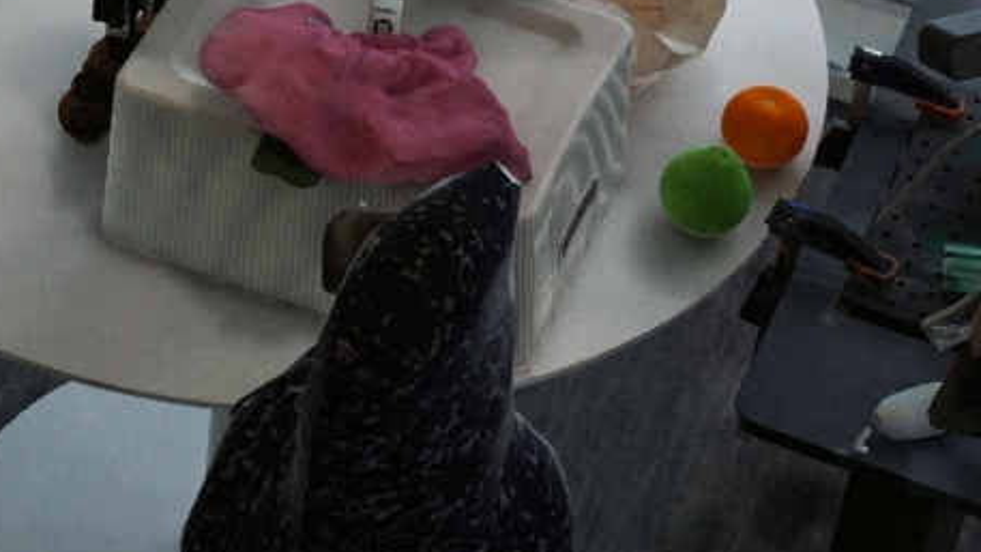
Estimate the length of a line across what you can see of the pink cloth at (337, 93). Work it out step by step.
Physical span: about 24.0 cm
Edge pixels: (201, 72), (510, 120)
Span in pixels = sqrt((510 - 201)^2 + (120 - 72)^2) = 313 px
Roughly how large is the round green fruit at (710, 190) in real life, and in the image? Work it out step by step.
Physical span: about 7.6 cm
Edge pixels: (659, 190), (751, 190)
Span in pixels = 751 - 659 = 92 px
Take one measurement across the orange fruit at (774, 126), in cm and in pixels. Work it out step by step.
Physical span: about 7.4 cm
Edge pixels: (721, 126), (808, 126)
Span in pixels = 808 - 721 = 87 px
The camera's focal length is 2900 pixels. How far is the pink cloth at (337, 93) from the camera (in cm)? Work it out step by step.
Distance from the camera = focal length * physical span / span in pixels = 2900 * 24.0 / 313 = 222.4 cm
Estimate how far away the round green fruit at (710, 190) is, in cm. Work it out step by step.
Distance from the camera = focal length * physical span / span in pixels = 2900 * 7.6 / 92 = 239.6 cm
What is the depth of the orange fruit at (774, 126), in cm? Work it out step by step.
Distance from the camera = focal length * physical span / span in pixels = 2900 * 7.4 / 87 = 246.7 cm
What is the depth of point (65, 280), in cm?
233.8
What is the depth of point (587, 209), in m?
2.40
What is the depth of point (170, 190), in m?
2.31
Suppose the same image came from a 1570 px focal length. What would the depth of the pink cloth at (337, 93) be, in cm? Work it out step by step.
Distance from the camera = focal length * physical span / span in pixels = 1570 * 24.0 / 313 = 120.4 cm
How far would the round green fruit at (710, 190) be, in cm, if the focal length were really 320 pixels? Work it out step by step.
Distance from the camera = focal length * physical span / span in pixels = 320 * 7.6 / 92 = 26.4 cm
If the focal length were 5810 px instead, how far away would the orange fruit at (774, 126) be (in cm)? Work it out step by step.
Distance from the camera = focal length * physical span / span in pixels = 5810 * 7.4 / 87 = 494.2 cm
